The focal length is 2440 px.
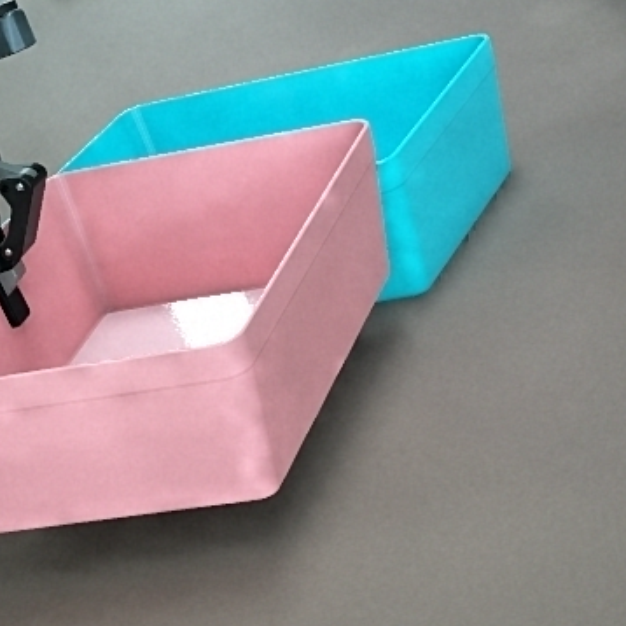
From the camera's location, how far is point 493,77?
179.4cm

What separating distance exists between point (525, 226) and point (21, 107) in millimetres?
913

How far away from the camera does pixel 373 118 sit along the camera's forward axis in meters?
1.860

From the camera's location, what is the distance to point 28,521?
1414 millimetres

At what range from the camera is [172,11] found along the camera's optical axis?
2661mm

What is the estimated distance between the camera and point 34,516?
1.411 metres

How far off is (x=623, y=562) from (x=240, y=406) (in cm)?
23.1

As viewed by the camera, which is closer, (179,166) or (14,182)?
(14,182)

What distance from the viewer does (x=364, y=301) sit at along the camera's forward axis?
1548 millimetres

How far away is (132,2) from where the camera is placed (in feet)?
9.072

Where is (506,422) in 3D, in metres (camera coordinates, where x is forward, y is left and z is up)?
(1.435, -0.114, -0.064)

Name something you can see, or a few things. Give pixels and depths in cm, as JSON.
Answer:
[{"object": "pink bin", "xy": [147, 347], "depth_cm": 160.9}]

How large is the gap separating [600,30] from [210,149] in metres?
0.566

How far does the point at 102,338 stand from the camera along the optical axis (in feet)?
5.400

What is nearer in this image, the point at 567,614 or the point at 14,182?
the point at 567,614

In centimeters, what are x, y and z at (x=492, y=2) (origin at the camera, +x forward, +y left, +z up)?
(226.8, -16.7, 29.0)

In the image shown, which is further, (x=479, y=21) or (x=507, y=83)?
(x=479, y=21)

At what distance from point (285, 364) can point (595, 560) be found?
0.232 metres
